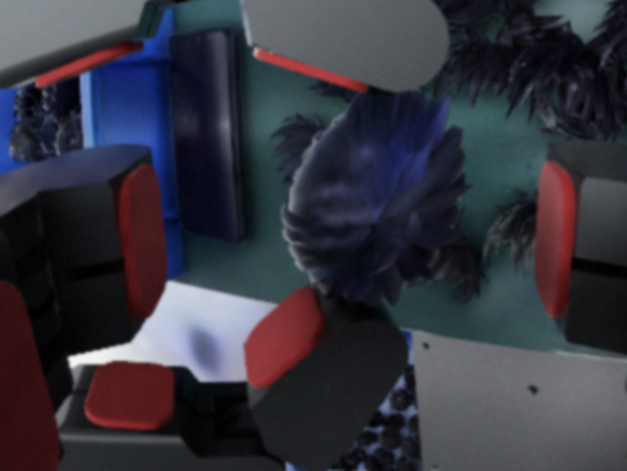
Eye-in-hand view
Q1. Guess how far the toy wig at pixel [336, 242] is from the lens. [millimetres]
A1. about 147 mm

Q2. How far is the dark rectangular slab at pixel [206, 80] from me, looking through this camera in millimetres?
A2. about 423 mm

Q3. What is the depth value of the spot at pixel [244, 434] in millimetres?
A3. about 177 mm

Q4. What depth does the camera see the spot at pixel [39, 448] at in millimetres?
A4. about 78 mm

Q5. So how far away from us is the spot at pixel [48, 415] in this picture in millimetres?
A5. about 83 mm

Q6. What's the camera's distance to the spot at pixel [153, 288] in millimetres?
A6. about 140 mm

